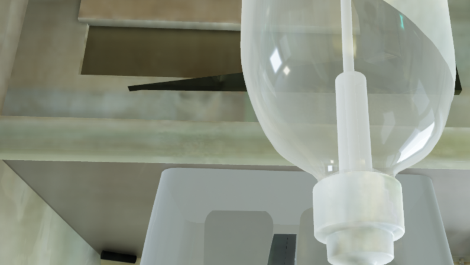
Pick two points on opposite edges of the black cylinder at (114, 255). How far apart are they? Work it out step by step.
Real size: about 6.6 cm
Opposite edges: (101, 254), (136, 259)
Size in the image = sqrt((136 - 101)^2 + (259 - 254)^2) = 35 px
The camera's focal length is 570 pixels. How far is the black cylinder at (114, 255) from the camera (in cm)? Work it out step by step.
Distance = focal length * real size / size in the image = 570 * 6.6 / 35 = 107.5 cm
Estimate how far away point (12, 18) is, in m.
0.712
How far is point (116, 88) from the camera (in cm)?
71.2
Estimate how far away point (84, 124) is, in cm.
65.2
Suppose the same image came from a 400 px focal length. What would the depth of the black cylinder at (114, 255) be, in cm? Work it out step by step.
Distance = focal length * real size / size in the image = 400 * 6.6 / 35 = 75.4 cm
